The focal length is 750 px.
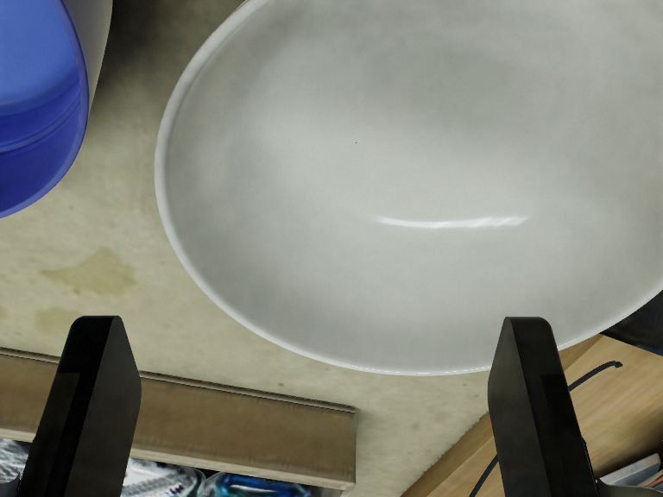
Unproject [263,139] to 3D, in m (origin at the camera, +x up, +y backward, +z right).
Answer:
(0.032, -0.223, -0.020)

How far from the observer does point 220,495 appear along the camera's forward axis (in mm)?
336

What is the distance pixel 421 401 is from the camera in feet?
1.126

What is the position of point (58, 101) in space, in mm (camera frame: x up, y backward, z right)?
(43, -220, -80)

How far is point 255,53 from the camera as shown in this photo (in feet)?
0.648

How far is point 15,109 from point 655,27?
17.9 centimetres

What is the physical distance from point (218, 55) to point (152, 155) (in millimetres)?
80

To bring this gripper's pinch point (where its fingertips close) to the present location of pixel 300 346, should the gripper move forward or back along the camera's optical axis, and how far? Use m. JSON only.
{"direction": "forward", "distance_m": 0.109}

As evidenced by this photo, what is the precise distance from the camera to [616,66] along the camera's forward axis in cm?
20.0

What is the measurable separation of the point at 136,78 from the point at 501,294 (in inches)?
5.22

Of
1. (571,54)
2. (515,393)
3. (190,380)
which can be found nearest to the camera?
(515,393)

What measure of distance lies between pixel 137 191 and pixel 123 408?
150mm

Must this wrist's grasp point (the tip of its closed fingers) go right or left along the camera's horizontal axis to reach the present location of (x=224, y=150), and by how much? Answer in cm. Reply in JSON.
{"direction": "left", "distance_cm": 2.7}

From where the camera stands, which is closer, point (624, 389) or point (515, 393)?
point (515, 393)

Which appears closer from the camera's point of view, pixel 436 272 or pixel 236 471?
pixel 436 272

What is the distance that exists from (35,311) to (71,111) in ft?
0.408

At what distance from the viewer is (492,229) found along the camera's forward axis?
0.812 ft

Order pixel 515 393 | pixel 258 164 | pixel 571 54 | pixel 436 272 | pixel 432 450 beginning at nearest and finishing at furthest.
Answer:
pixel 515 393
pixel 571 54
pixel 258 164
pixel 436 272
pixel 432 450

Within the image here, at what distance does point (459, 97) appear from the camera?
220 millimetres

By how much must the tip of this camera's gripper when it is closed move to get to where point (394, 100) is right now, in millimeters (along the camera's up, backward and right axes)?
(57, -96, 21)

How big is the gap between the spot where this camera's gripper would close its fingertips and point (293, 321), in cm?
11.2

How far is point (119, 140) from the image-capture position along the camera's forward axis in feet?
0.791

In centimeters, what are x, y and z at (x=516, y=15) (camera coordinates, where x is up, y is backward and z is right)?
(6.2, -19.9, 4.9)

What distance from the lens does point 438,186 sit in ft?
0.797

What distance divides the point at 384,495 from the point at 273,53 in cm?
28.1

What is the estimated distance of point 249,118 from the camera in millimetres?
215
